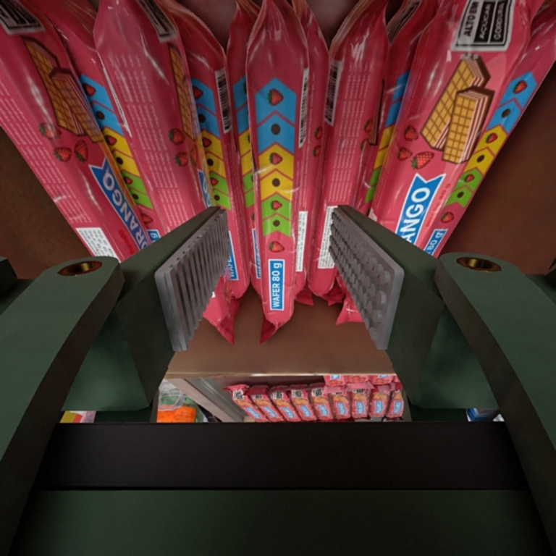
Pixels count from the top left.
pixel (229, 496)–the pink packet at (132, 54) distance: 139 mm
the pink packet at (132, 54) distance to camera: 98 mm
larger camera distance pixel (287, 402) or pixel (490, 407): pixel (287, 402)
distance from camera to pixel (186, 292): 63 mm
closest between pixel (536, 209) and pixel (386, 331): pixel (386, 331)
